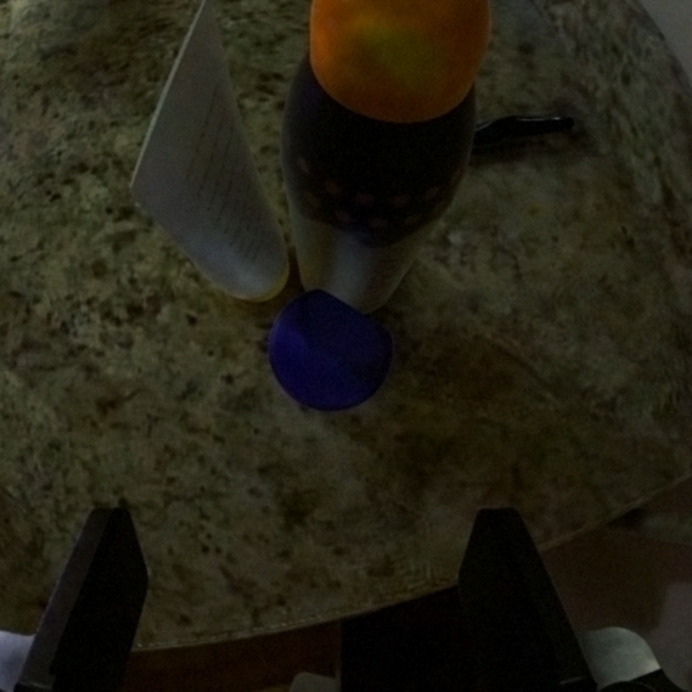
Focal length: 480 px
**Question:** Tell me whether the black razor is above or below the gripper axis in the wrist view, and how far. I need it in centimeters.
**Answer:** 8.5 cm up

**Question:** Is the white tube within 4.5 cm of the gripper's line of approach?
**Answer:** no

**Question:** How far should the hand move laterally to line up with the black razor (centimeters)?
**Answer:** 12.3 cm right

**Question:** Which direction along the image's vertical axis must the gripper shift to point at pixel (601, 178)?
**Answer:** up

